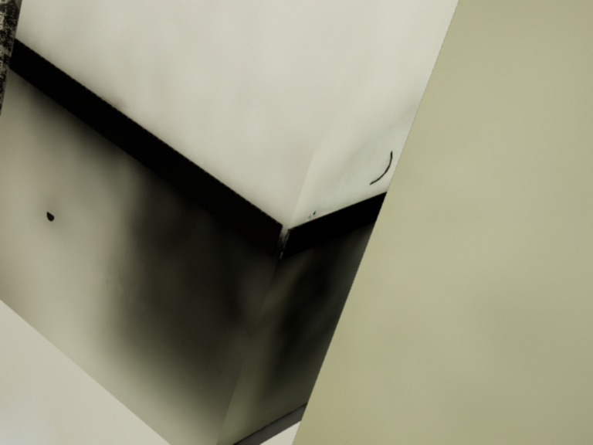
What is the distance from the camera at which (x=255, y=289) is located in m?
3.902

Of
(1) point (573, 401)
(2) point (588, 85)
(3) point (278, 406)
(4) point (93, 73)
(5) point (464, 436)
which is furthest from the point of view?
(3) point (278, 406)

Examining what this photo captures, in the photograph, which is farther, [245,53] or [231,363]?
[231,363]

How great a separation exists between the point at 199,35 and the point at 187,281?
0.815 m

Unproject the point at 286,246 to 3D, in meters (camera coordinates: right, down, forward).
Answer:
(-0.032, 0.074, 3.802)

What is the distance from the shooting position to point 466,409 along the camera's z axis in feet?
12.491

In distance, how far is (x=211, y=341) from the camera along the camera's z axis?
4081 millimetres

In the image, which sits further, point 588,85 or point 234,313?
point 234,313

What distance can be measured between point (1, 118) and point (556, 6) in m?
2.116

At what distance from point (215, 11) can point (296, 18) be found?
305 millimetres

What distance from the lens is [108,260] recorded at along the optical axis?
430.5cm

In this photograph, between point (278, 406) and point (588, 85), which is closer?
point (588, 85)

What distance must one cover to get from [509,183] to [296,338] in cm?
105.1

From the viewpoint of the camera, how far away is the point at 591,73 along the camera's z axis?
3.294 meters

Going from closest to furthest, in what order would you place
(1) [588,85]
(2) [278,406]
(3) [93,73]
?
(1) [588,85] → (3) [93,73] → (2) [278,406]

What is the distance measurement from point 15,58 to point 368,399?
169.7cm

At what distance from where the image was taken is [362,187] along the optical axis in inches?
157.39

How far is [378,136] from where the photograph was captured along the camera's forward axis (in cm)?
389.3

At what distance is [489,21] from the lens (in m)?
3.444

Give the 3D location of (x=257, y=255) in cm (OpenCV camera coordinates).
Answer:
(-12.1, 10.1, 386.4)

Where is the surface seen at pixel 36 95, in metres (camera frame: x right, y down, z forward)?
(-0.901, -0.441, 4.334)

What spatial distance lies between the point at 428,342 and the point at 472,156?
0.623 metres

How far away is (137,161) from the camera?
4.099m
